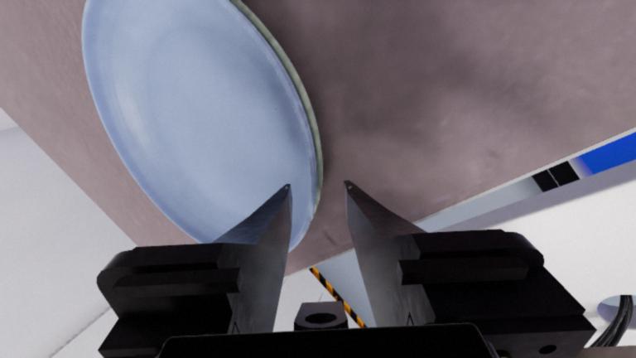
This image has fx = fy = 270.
### To aim straight at the surface at (x=332, y=3), how far up or down in the tool frame should the gripper travel? In mm, please. Just the number. Use signs: + is down.
-85

### How far is it, along the gripper's heading, from the fingertips to the surface at (x=349, y=74)? In mm, please. Just the number.
39

### Determine the axial distance between the fingertips and the surface at (x=402, y=172). In mm, please. Just the number.
24

